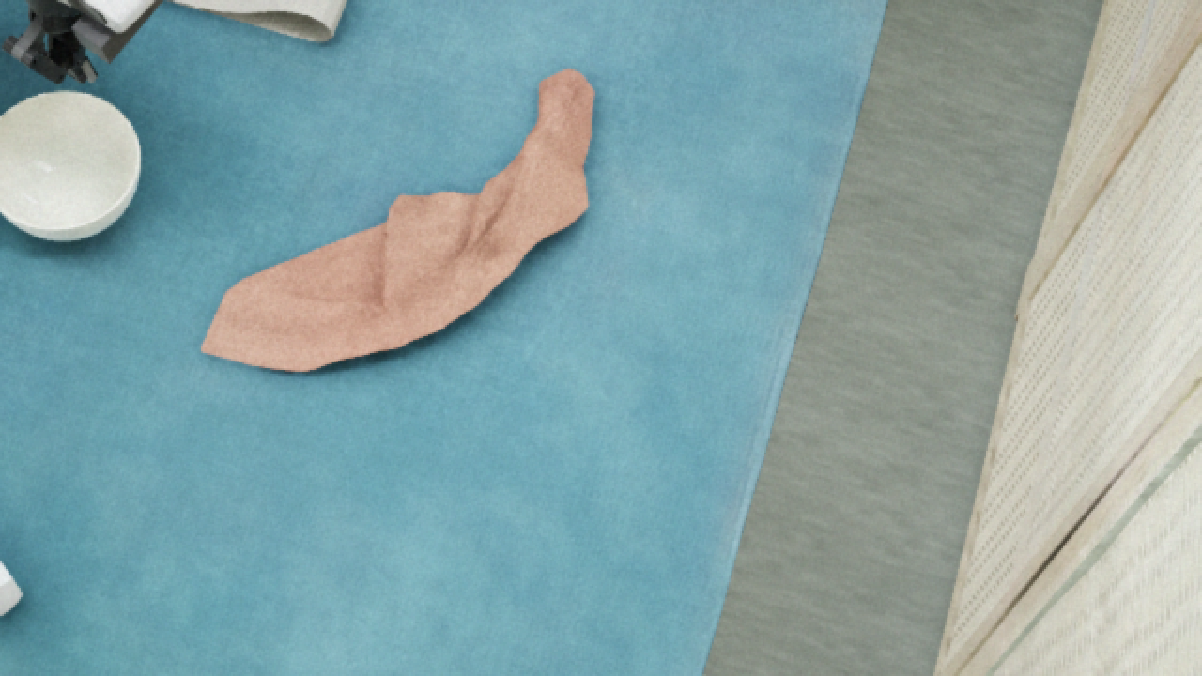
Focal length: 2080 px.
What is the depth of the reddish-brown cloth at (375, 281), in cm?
162.4
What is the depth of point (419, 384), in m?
1.55
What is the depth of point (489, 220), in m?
1.58
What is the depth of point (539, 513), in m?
1.52
